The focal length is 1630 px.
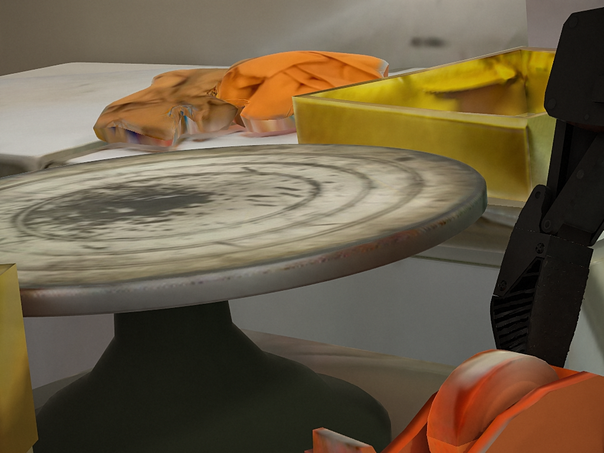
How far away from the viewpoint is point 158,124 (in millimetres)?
1491

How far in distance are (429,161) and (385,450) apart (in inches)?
7.32

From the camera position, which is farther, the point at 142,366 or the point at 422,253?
the point at 422,253

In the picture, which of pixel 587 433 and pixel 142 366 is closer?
pixel 587 433

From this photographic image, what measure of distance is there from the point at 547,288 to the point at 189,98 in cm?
90.1

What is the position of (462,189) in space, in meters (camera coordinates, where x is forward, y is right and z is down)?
(0.699, 0.069, -0.016)

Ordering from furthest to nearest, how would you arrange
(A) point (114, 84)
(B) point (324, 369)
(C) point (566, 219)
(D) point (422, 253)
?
(A) point (114, 84) > (D) point (422, 253) > (B) point (324, 369) > (C) point (566, 219)

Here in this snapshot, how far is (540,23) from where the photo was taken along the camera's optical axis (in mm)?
1586

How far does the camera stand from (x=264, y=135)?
152.5cm

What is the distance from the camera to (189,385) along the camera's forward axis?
70.8cm

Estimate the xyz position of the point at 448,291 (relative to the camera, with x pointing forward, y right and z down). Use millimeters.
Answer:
(1205, 109, 48)

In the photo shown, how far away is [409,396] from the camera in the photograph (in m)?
0.807

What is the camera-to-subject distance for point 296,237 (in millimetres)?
639

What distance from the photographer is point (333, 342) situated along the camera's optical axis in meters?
1.298

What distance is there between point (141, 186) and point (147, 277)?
0.183m

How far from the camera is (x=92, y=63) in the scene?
7.342 feet

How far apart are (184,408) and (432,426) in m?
0.129
